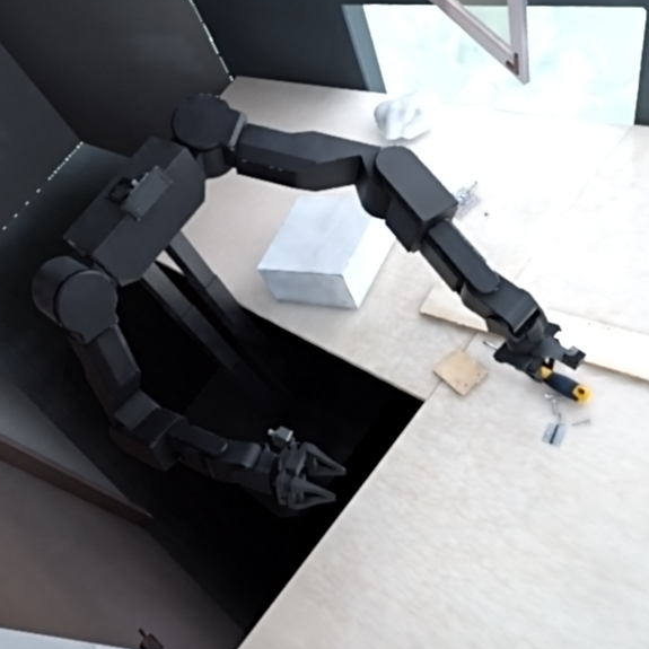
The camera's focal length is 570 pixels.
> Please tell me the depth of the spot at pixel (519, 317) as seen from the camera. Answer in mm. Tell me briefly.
Depth: 985 millimeters.
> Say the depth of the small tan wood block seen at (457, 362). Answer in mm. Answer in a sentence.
The small tan wood block seen at (457, 362) sits about 1192 millimeters away.
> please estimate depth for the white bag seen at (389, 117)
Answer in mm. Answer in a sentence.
That's 1586 millimeters.
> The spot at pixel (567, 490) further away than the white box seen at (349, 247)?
no
